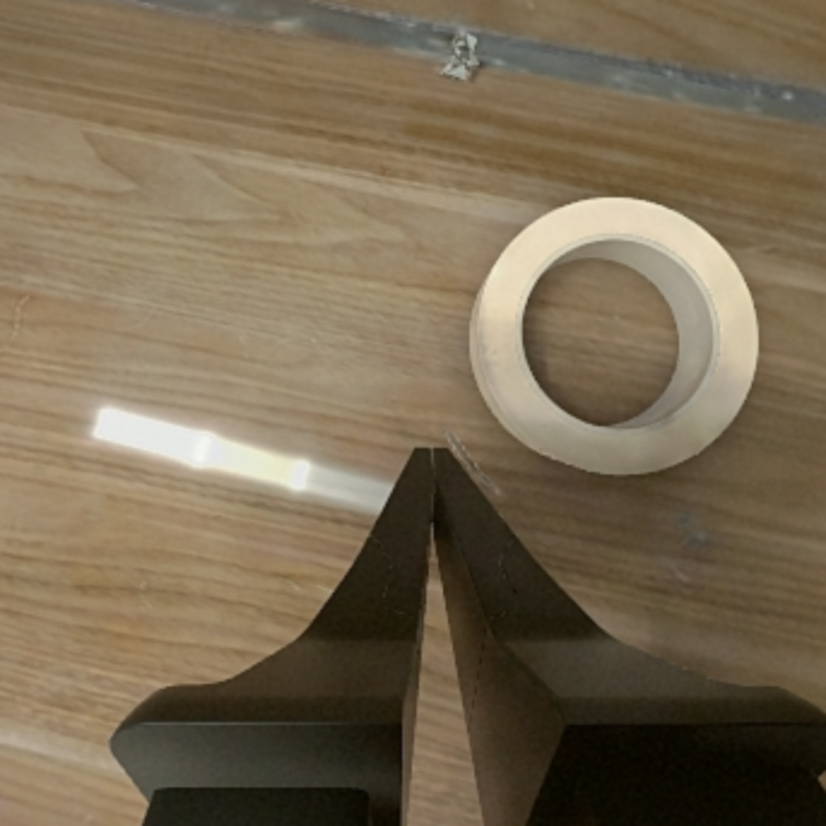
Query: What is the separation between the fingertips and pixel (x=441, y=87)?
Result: 195 millimetres from the fingertips.
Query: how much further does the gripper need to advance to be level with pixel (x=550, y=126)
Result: About 164 millimetres, forward only.
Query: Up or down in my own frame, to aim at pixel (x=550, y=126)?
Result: Up from the camera's view.
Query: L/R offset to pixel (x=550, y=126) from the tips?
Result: Maybe 66 millimetres to the right.
